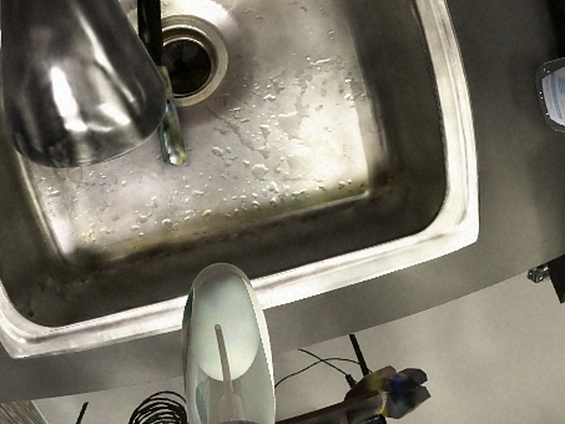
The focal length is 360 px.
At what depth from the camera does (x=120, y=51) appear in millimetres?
103

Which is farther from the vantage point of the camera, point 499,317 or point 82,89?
point 499,317

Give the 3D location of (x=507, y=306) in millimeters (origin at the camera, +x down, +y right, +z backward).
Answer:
(409, 1146, -1521)

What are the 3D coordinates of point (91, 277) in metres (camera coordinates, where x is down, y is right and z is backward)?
(0.081, -0.246, -0.411)

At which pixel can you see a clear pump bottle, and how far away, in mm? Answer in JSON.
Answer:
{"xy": [230, 375], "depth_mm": 108}

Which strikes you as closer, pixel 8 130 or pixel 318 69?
pixel 8 130

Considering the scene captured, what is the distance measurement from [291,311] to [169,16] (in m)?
0.366

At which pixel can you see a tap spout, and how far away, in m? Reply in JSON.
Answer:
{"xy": [53, 40], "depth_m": 0.091}

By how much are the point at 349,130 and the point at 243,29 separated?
17.5 centimetres

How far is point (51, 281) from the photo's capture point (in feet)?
1.234

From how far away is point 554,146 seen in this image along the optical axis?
0.361 metres

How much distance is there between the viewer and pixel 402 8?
12.26 inches

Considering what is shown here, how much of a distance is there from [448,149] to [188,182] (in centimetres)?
29.1

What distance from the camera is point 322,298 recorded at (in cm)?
34.1

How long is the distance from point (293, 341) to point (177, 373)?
4.97 inches

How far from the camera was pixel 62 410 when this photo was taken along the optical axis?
1.221 meters

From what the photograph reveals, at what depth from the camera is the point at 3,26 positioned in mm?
86

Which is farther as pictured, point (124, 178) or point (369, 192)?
point (369, 192)

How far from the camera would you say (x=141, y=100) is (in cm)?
11.2
